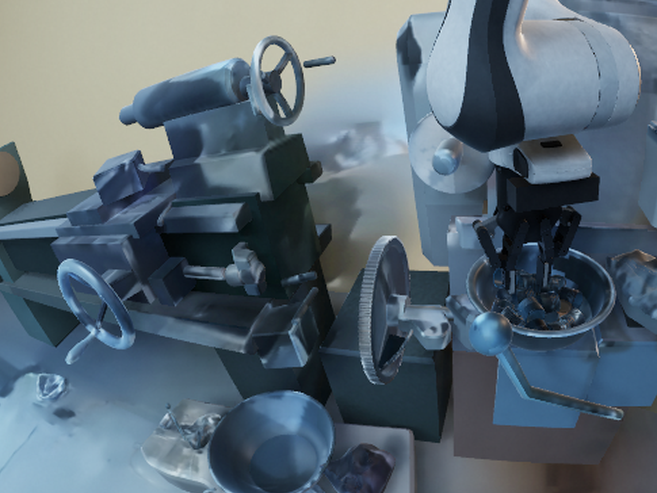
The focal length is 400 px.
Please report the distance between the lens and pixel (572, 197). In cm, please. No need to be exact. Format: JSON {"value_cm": 32}
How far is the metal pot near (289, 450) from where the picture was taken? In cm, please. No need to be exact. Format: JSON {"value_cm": 97}
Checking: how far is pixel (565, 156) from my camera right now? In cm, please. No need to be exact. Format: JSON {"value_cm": 30}
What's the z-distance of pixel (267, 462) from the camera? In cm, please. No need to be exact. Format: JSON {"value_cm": 95}
